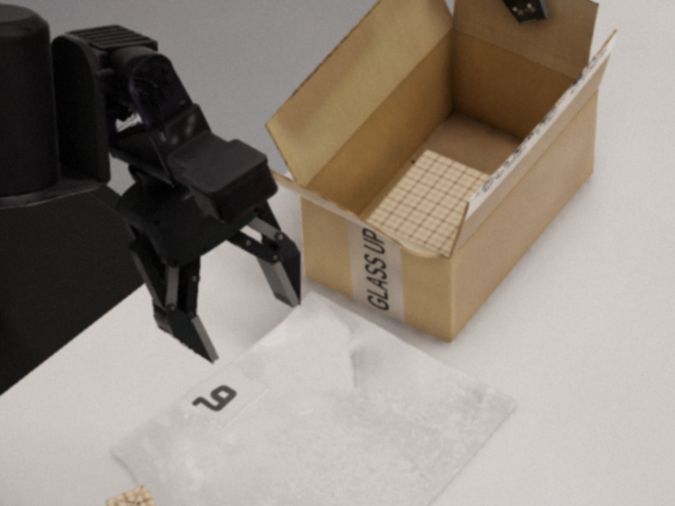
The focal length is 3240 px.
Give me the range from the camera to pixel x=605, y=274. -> 8.5ft
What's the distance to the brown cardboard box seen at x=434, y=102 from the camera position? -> 8.8ft
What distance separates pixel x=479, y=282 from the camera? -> 8.3ft
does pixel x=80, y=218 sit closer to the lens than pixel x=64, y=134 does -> no
